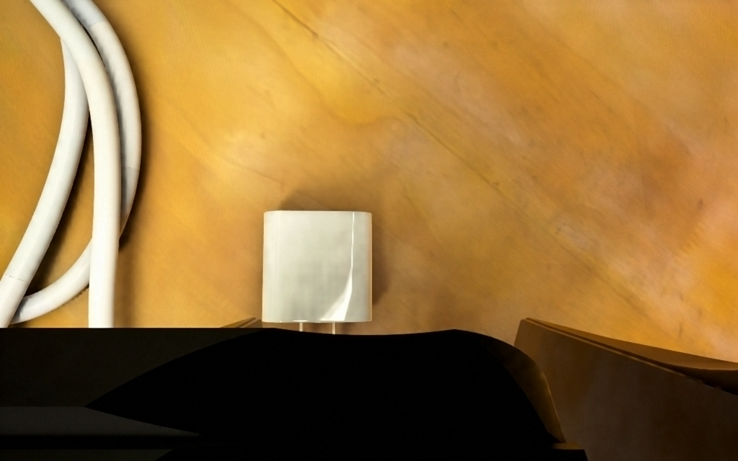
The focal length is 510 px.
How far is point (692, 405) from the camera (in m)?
0.07
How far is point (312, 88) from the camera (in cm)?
22.7
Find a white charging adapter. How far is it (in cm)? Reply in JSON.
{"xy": [316, 249], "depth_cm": 19.2}
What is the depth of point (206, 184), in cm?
21.9
